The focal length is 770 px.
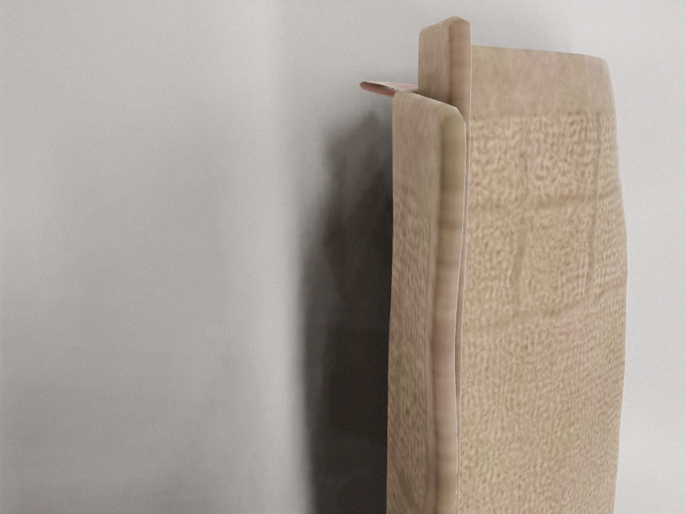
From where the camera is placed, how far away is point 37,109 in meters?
0.114

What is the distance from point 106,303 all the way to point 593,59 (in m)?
0.145

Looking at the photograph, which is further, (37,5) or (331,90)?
(331,90)

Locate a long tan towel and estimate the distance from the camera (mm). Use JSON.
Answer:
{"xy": [532, 192], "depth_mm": 192}

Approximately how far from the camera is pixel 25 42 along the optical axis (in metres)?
0.112

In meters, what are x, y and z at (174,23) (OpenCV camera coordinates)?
(-0.029, -0.040, 0.131)

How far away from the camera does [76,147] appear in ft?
0.392

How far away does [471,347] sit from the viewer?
0.619 feet

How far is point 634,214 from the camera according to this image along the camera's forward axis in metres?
0.305

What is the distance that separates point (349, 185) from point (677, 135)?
22.1 centimetres

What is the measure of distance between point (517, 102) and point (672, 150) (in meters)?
0.178

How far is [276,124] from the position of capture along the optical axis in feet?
0.497

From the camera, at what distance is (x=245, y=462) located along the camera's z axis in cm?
15.5

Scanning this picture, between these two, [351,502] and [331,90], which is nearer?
[331,90]

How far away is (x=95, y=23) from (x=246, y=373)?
0.231ft

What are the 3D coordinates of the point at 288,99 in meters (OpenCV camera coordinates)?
(-0.011, -0.032, 0.153)

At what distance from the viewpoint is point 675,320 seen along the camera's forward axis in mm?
359
